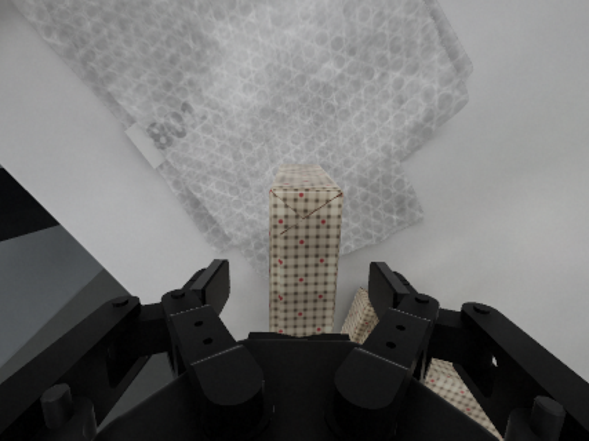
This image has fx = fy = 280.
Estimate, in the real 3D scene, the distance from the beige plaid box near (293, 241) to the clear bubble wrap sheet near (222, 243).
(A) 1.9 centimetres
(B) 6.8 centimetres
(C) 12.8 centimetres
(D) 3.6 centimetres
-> C
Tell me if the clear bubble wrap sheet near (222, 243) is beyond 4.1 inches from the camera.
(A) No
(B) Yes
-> B
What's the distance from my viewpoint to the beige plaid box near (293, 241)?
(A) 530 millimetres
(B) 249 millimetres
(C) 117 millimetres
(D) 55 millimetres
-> C
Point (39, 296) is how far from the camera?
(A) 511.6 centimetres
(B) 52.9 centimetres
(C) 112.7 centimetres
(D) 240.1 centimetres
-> C
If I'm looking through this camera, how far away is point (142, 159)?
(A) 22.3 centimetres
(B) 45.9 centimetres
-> A
